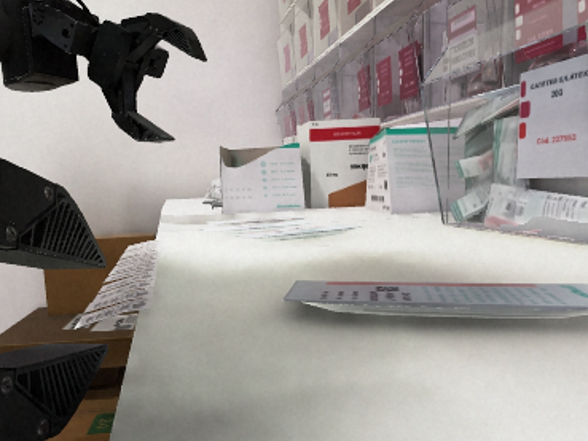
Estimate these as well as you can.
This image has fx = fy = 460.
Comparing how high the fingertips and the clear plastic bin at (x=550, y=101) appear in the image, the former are lower.
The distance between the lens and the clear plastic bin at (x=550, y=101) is 13.1 inches.
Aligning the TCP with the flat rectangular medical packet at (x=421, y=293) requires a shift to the right.
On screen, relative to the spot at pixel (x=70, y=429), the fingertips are higher.
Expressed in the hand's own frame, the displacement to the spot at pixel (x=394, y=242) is 6.9 inches to the right, 2.0 inches up and 8.3 inches forward.
